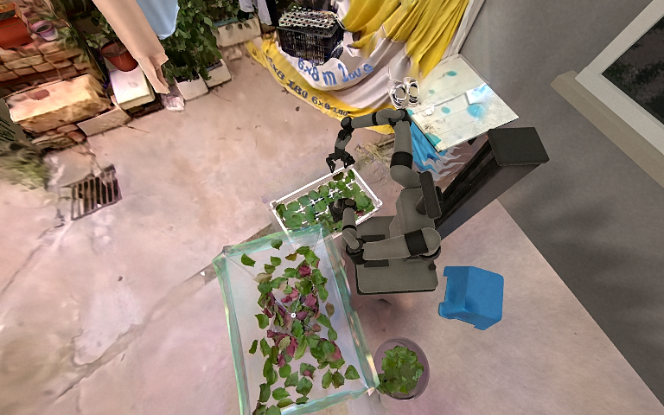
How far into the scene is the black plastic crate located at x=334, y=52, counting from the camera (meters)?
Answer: 2.47 m.
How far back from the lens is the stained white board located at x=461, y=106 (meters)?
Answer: 1.62 m.
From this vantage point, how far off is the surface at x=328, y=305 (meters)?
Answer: 1.30 m.
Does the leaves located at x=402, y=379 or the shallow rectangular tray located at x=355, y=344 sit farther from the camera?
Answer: The leaves.
